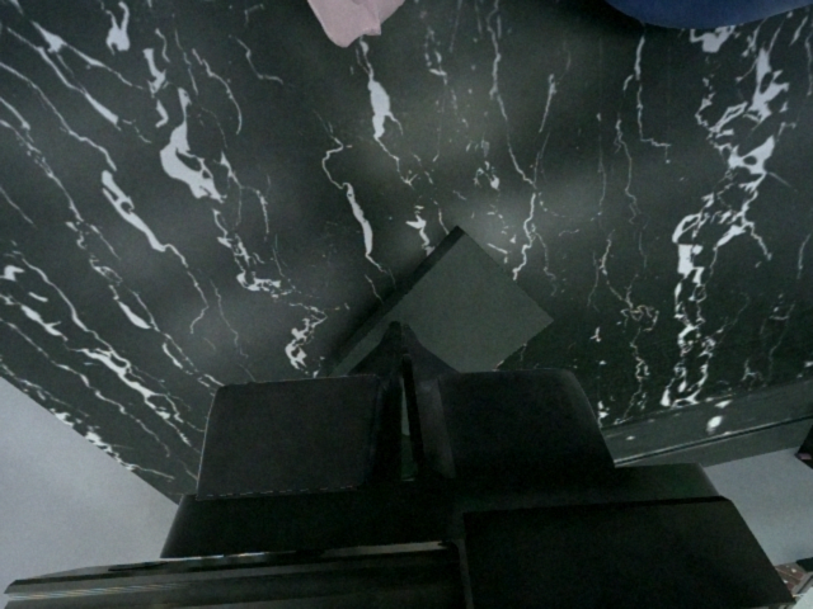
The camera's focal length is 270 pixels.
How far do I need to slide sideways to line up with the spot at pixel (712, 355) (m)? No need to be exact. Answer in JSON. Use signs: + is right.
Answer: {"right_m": 0.29}
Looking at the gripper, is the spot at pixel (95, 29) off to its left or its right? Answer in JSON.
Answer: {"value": "left"}
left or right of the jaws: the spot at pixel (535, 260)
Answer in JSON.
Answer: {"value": "right"}
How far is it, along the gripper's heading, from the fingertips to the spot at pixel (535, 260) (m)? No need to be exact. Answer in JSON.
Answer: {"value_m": 0.06}
